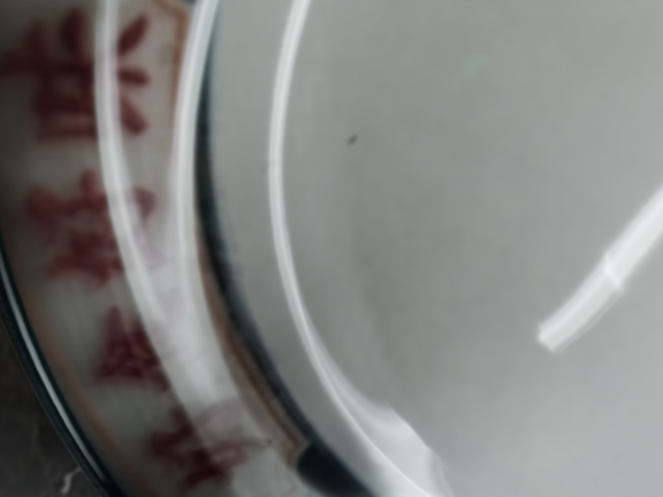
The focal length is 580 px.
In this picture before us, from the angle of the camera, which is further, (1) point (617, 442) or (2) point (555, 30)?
(1) point (617, 442)

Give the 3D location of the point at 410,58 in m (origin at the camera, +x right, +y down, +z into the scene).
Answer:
(0.009, -0.022, 0.066)

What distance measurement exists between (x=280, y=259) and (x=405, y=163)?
0.021 metres

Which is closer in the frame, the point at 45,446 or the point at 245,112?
the point at 245,112

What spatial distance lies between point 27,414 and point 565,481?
3.63 inches

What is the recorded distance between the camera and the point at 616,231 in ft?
0.233

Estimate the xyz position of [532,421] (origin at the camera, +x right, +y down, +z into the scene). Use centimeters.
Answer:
(3.0, 2.6, 8.6)

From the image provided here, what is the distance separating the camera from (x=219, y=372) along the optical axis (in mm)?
82

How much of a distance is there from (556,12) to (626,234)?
0.093ft

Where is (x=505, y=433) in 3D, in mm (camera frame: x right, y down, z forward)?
(27, 28, 88)

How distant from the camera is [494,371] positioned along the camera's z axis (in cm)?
8.4

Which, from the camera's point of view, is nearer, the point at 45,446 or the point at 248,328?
the point at 248,328

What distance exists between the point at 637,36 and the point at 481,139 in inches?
0.75

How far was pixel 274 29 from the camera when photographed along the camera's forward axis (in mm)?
64

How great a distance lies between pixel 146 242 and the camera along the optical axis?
72 millimetres

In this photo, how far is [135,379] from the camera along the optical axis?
0.079 meters

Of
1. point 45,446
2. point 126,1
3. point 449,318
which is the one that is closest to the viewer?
point 126,1

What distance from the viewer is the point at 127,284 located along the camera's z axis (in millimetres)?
74

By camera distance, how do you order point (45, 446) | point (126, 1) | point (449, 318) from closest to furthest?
1. point (126, 1)
2. point (449, 318)
3. point (45, 446)

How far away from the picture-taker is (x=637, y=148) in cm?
6.6

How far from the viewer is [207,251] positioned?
7.5cm

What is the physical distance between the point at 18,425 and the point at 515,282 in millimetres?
89

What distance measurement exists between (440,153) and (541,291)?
0.077ft
